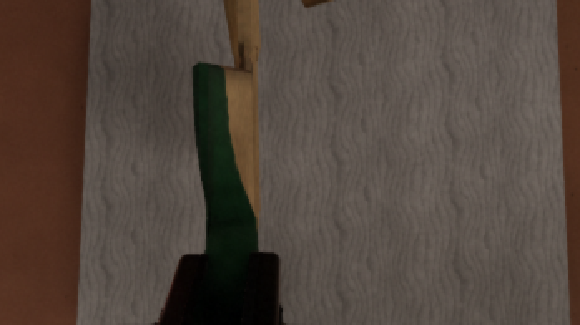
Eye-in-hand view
What is the depth value of the point at (253, 269)?
=> 15.4 centimeters.
Is the point at (472, 198) or the point at (2, 125) the nearer one?
=> The point at (472, 198).
Can you tell how far the point at (100, 161) is from the camera?
=> 70.7 centimeters.
How far apart, point to point, are the point at (472, 198) and the point at (2, 125)?
=> 49.5 centimeters.
Estimate the true distance between the point at (253, 269) and the point at (233, 121).
=> 5.4 centimeters.
